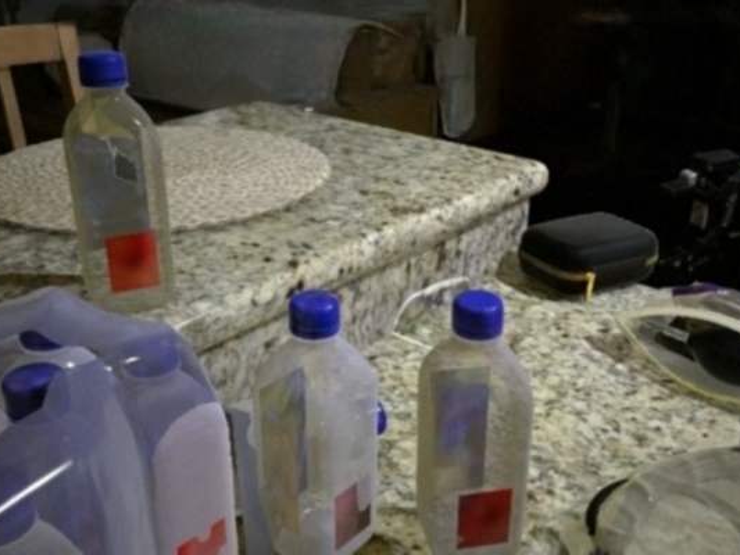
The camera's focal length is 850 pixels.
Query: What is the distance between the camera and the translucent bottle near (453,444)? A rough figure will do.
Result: about 50 cm
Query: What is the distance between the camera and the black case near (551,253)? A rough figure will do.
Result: about 90 cm
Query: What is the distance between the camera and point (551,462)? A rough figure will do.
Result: about 65 cm
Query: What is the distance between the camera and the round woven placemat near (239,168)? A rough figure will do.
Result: about 93 cm
